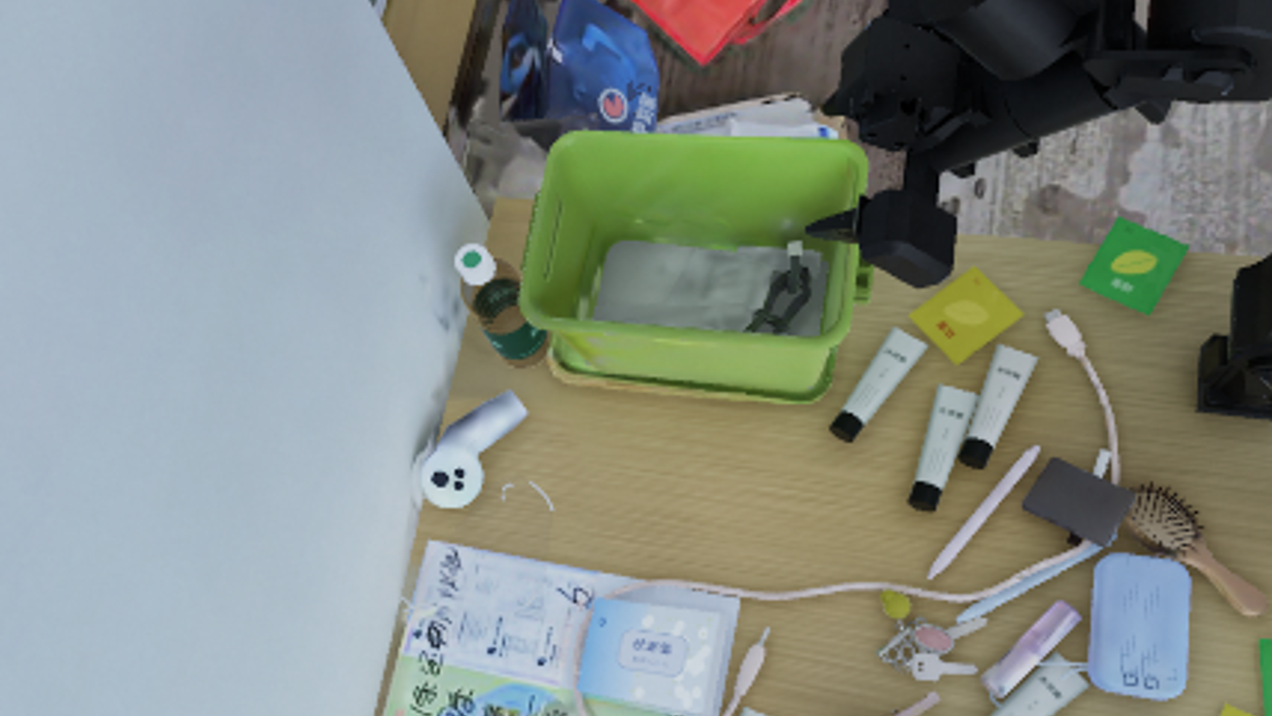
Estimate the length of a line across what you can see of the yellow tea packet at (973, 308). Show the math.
Real span: about 7.3 cm
Edges: (933, 339), (998, 290)
Span in pixels = sqrt((998 - 933)^2 + (339 - 290)^2) = 81 px
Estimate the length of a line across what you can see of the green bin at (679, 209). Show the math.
Real span: about 21.2 cm
Edges: (693, 379), (700, 134)
Span in pixels = sqrt((700 - 693)^2 + (379 - 134)^2) = 245 px
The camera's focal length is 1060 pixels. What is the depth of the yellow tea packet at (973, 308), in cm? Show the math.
Distance = focal length * real span / span in pixels = 1060 * 7.3 / 81 = 95.5 cm
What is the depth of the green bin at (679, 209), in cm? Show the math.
Distance = focal length * real span / span in pixels = 1060 * 21.2 / 245 = 91.7 cm
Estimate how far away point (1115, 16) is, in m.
0.510
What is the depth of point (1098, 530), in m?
0.862
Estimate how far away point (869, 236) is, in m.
0.623
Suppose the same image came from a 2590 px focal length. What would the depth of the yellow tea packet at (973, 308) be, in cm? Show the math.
Distance = focal length * real span / span in pixels = 2590 * 7.3 / 81 = 233.4 cm
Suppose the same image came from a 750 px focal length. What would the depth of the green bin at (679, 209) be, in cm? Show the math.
Distance = focal length * real span / span in pixels = 750 * 21.2 / 245 = 64.9 cm
